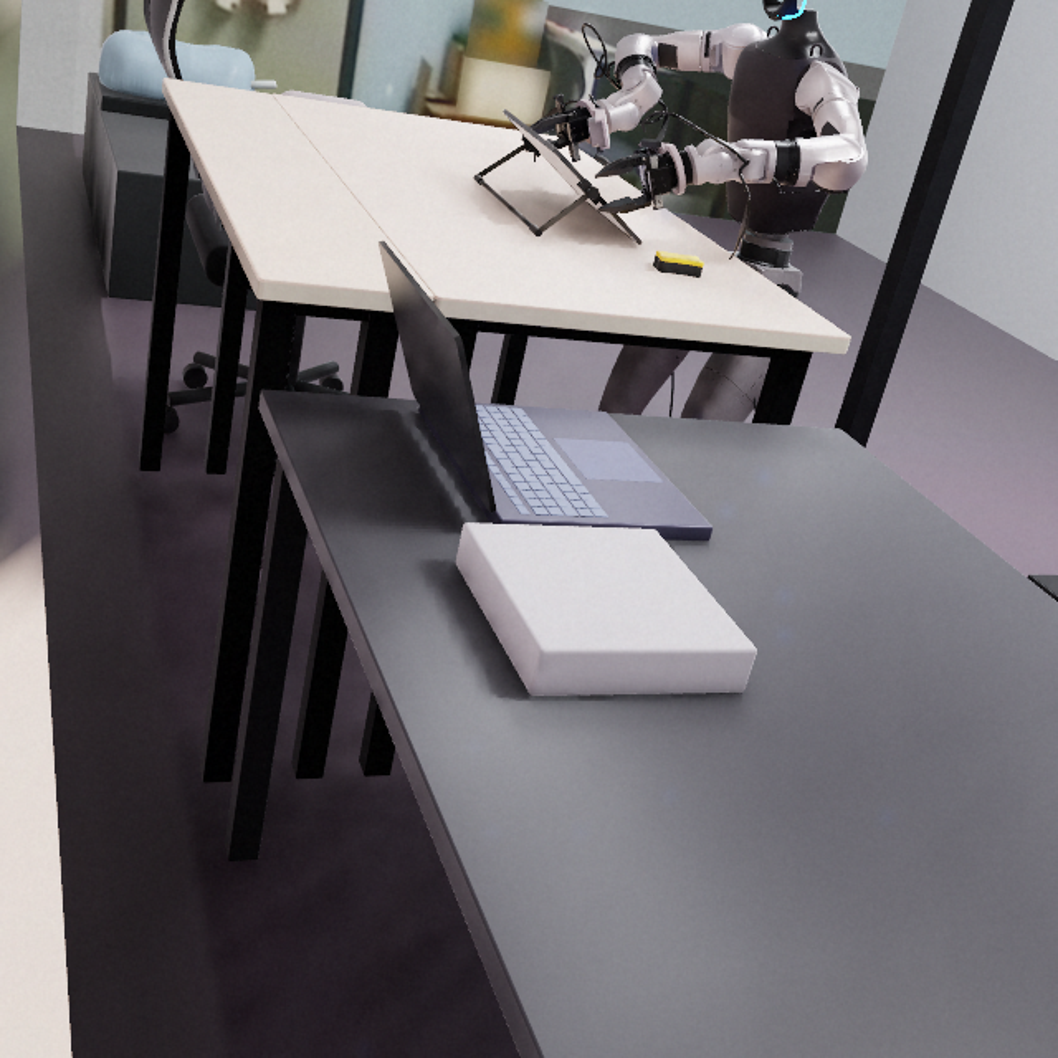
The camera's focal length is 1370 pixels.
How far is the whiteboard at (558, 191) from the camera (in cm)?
196.5
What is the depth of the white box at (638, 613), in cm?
119.9
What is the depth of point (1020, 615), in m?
1.437
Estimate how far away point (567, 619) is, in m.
1.133
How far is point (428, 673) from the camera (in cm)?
110.0
